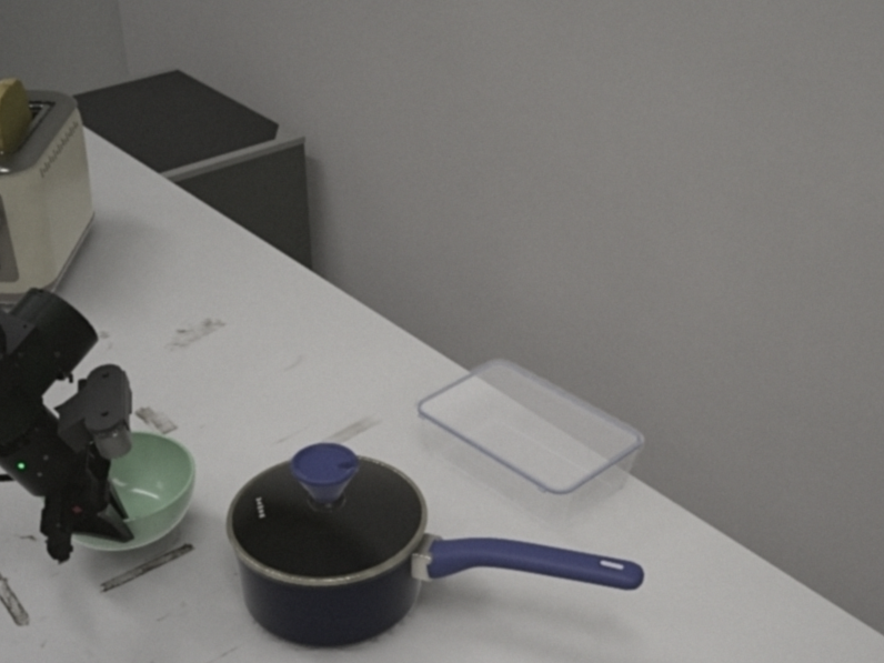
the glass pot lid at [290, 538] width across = 4.5 inches.
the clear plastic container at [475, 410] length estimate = 8.2 inches.
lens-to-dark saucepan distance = 39.9 inches.
